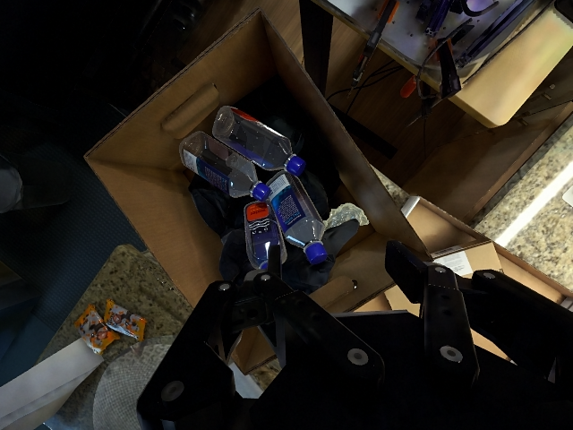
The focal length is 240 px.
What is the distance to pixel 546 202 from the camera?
518 mm

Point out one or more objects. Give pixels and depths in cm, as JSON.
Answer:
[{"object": "bottle", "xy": [235, 131], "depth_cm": 41.8}, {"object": "snack packet", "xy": [87, 331], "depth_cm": 51.4}]

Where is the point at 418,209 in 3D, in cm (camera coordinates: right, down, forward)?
(29.4, -1.3, 54.5)

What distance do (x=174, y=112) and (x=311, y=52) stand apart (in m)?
0.61

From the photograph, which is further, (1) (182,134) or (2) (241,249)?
(2) (241,249)

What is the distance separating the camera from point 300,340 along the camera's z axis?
96 mm

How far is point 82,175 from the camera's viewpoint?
155.3 cm

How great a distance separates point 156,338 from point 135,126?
1.412 feet

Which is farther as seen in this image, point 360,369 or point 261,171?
point 261,171

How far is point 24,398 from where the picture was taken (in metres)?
0.41

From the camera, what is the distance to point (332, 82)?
4.382ft

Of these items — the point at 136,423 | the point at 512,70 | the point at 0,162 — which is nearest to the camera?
the point at 512,70

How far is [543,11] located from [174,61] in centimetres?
155.2

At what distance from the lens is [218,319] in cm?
9.0

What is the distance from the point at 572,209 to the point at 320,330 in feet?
2.42

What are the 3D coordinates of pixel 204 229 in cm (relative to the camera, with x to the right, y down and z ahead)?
(-17.4, 3.1, 51.9)

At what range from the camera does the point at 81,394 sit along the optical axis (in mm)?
559

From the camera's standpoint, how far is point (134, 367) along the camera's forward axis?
53.0 centimetres
